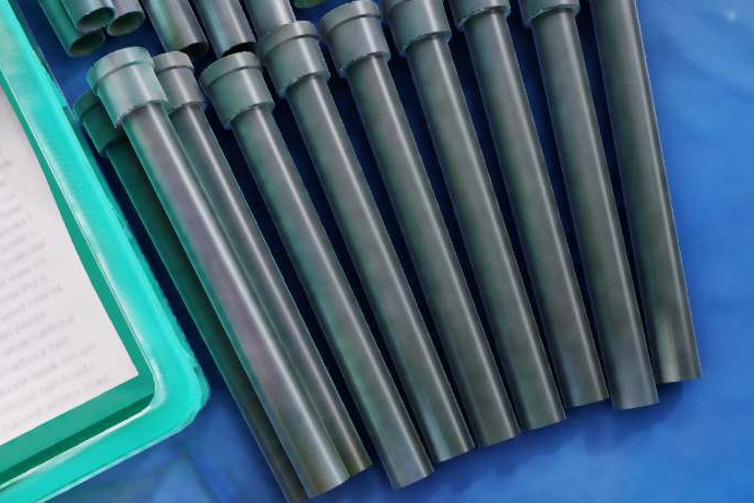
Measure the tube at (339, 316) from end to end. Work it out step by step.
Real span ≈ 21.7 cm
Edge pixels: (246, 110), (415, 482)
Span in pixels = √((415 − 246)² + (482 − 110)²) = 409 px
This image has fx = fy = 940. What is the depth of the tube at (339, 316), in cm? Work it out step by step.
Distance from the camera = focal length × real span ÷ span in pixels = 940 × 21.7 ÷ 409 = 49.9 cm
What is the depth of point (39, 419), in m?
0.37
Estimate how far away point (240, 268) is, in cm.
48.2
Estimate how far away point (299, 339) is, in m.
0.50
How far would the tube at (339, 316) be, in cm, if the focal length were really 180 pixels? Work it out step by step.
Distance from the camera = focal length × real span ÷ span in pixels = 180 × 21.7 ÷ 409 = 9.6 cm
